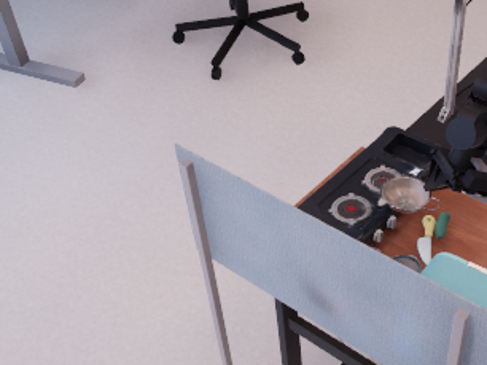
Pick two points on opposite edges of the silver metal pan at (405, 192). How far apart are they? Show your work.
Physical span ≈ 9.9 cm
Edge pixels: (380, 195), (430, 195)
Apparent span = 430 - 380 = 50 px
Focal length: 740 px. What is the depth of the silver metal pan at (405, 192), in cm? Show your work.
Depth = focal length * physical span / apparent span = 740 * 9.9 / 50 = 146.5 cm
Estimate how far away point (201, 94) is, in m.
3.140
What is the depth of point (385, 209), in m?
1.516
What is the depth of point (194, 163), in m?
1.437
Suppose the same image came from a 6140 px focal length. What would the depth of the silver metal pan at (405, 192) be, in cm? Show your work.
Depth = focal length * physical span / apparent span = 6140 * 9.9 / 50 = 1215.7 cm
